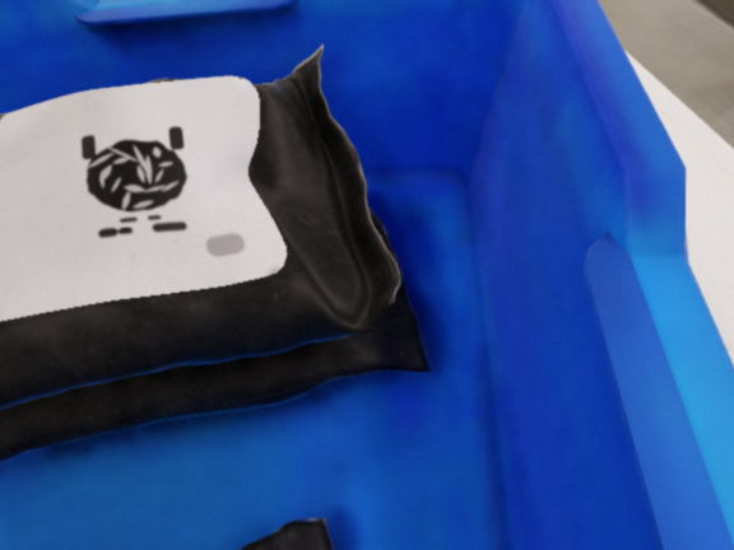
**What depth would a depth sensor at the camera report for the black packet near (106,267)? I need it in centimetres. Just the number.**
11.8

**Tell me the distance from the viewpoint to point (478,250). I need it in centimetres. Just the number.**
19.5

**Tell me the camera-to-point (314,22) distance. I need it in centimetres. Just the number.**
19.3

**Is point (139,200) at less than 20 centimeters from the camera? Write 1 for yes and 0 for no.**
1

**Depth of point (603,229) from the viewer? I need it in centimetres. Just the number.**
11.6

